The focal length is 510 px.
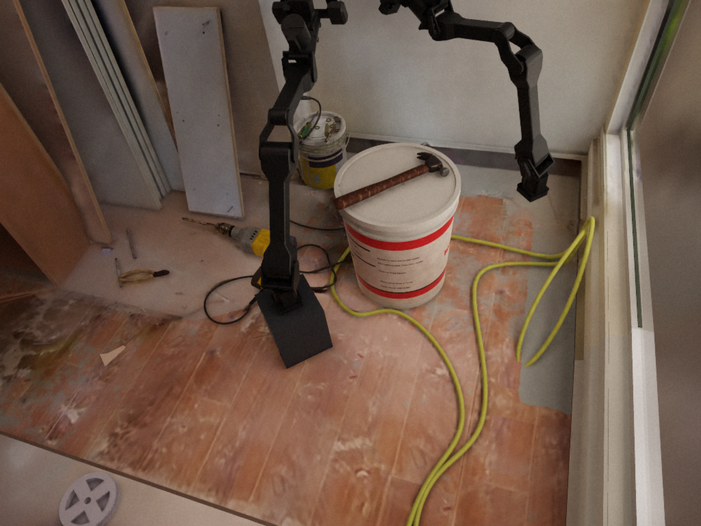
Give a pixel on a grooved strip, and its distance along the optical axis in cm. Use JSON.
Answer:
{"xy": [161, 177], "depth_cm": 187.3}

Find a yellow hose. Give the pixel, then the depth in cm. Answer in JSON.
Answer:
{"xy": [415, 516], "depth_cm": 110.0}

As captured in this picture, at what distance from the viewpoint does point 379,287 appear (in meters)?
1.404

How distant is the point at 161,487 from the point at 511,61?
131.3 centimetres

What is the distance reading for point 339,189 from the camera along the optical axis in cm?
128.1

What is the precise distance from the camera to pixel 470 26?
125.9 cm

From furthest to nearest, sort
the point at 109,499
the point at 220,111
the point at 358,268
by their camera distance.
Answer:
1. the point at 220,111
2. the point at 358,268
3. the point at 109,499

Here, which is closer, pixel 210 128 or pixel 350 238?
pixel 350 238

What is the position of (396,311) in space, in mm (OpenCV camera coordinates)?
(132, 140, 1452)

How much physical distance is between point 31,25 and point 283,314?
3.606 feet

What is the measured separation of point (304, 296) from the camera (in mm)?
1311

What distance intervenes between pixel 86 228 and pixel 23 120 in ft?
1.368

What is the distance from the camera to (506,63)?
48.18 inches

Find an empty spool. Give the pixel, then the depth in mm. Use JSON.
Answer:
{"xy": [87, 506], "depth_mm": 1171}

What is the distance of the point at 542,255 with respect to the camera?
5.002 feet

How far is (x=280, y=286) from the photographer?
1210mm

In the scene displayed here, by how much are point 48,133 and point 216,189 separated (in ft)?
1.718

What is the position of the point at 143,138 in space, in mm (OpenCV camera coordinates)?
(-715, -431, 1748)

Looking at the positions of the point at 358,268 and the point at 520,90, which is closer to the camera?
the point at 520,90

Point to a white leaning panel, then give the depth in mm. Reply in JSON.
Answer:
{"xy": [198, 46], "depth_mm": 1513}

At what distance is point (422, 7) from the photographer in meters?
1.325
